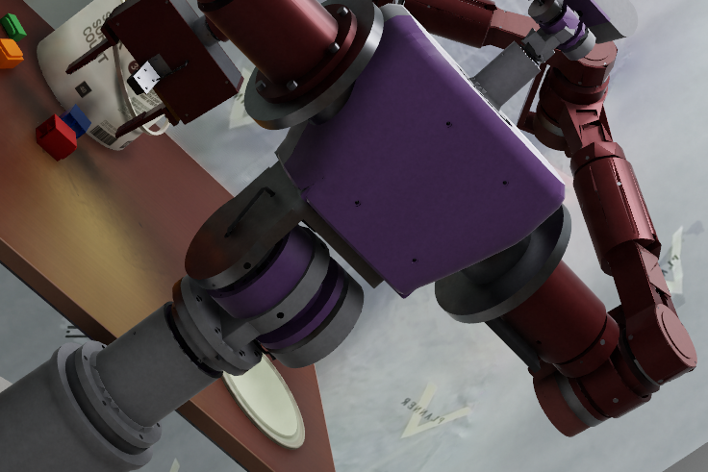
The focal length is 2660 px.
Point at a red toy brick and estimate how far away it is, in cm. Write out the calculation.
Location: (46, 137)
Edges: (42, 124), (71, 152)
Apparent span = √((71 - 42)² + (152 - 124)²) = 40 px
Physical span ≈ 5.1 cm
Depth = focal length · physical span / apparent span = 2660 · 5.1 / 40 = 339.1 cm
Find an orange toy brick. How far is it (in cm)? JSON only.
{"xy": [3, 52], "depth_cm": 321.5}
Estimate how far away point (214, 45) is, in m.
3.213
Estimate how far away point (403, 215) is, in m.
2.775
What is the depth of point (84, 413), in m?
2.877
